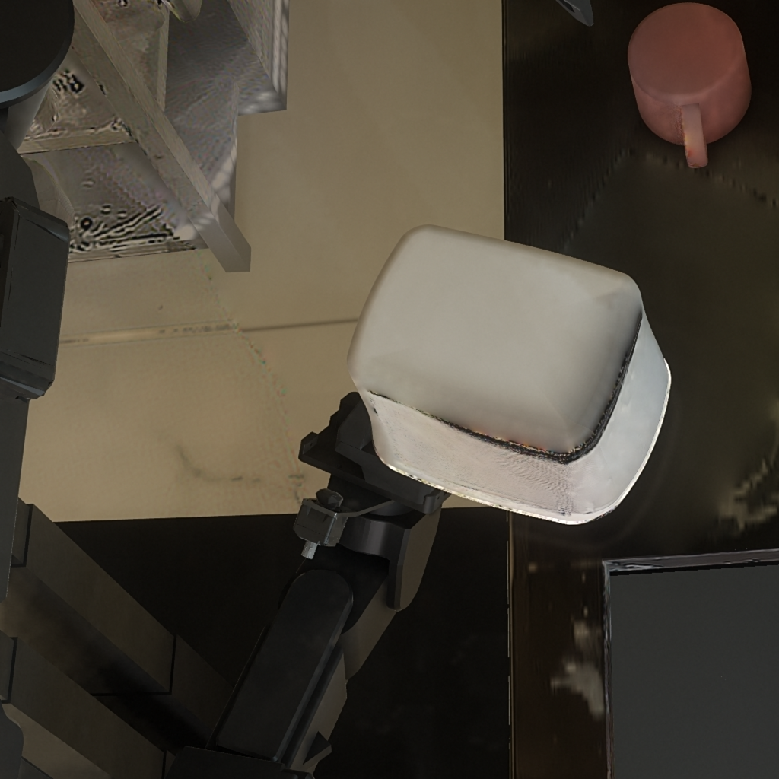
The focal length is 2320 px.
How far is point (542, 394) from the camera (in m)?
1.358
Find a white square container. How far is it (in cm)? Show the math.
Pixel: (545, 358)
Edge pixels: (354, 330), (663, 419)
Apparent size = √((663 - 354)² + (419 - 330)²) = 322 px
Real size ≈ 20.5 cm
Depth = focal length × real size / apparent size = 2320 × 20.5 / 322 = 147.7 cm
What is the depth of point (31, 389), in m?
1.086
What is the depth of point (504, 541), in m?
2.187
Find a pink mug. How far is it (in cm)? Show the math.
Pixel: (701, 77)
Edge pixels: (675, 3), (707, 155)
Apparent size = √((707 - 675)² + (155 - 3)²) = 155 px
Real size ≈ 10.3 cm
Depth = focal length × real size / apparent size = 2320 × 10.3 / 155 = 154.2 cm
